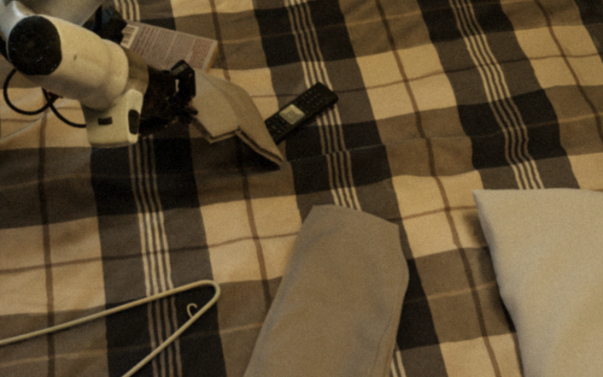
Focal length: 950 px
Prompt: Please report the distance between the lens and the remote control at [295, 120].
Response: 1.59 m.

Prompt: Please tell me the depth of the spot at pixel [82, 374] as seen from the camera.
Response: 1.32 m.

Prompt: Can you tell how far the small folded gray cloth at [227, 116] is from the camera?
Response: 1.42 m.

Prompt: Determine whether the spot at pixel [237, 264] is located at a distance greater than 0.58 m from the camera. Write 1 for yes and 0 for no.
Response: 1

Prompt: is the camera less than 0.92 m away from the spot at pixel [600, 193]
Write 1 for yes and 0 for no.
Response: 0

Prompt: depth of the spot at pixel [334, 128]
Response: 1.63 m.

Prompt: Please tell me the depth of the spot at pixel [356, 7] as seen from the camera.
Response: 1.80 m.

